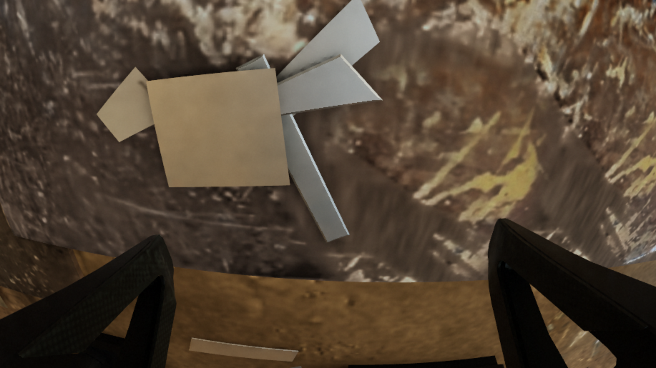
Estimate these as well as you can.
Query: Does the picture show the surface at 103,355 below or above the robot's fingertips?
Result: below
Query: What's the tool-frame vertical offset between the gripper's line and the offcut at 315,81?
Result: up by 11 mm
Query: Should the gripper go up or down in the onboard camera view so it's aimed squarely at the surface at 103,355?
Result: down
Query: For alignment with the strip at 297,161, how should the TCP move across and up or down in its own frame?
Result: left by 13 mm / down by 38 mm
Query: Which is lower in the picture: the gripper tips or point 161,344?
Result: point 161,344
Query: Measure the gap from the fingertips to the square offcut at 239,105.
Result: about 117 mm
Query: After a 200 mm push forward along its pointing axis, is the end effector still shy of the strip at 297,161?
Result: no
